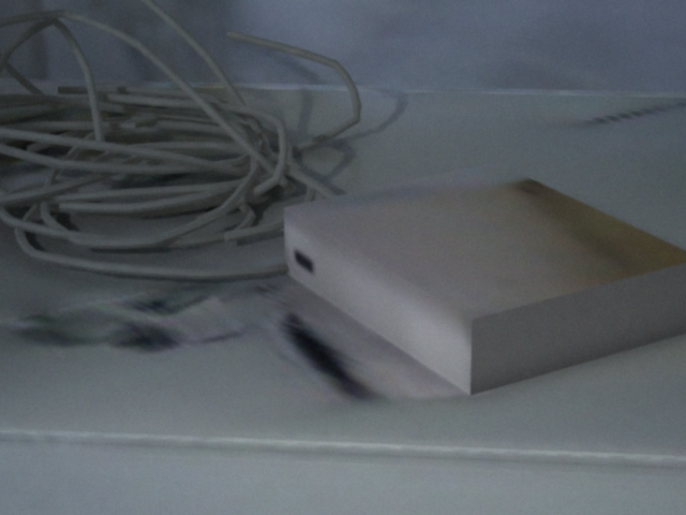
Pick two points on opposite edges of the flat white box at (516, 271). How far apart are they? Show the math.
Physical span: about 11.4 cm
Endpoints: (341, 309), (662, 240)
Span in the image = sqrt((662 - 341)^2 + (309 - 240)^2) = 328 px
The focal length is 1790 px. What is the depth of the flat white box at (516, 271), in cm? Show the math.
Depth = focal length * physical span / span in the image = 1790 * 11.4 / 328 = 62.2 cm
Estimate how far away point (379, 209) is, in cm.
65.5
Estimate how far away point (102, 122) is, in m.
0.792
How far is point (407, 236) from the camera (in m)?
0.630
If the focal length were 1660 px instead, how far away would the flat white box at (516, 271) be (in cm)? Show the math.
Depth = focal length * physical span / span in the image = 1660 * 11.4 / 328 = 57.7 cm
